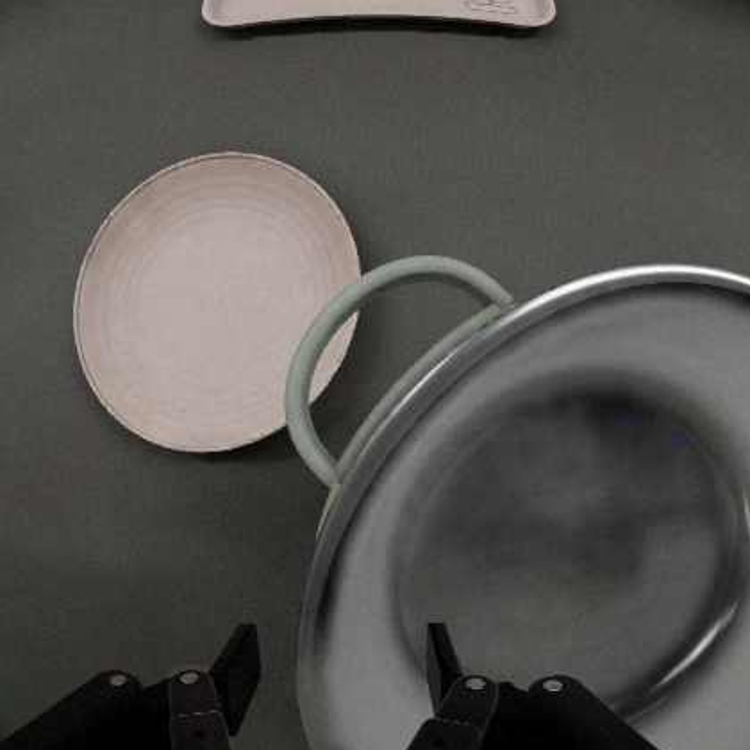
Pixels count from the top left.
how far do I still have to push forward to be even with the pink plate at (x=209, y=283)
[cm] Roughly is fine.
16cm
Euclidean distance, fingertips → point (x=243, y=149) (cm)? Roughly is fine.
34cm
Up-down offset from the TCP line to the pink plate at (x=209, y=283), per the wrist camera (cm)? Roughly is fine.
17cm up
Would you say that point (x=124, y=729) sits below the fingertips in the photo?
yes
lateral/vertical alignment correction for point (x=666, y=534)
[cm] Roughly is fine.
16cm to the right, then 2cm up
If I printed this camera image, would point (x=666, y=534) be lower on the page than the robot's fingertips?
no
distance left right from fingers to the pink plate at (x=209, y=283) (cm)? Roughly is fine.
10cm to the left
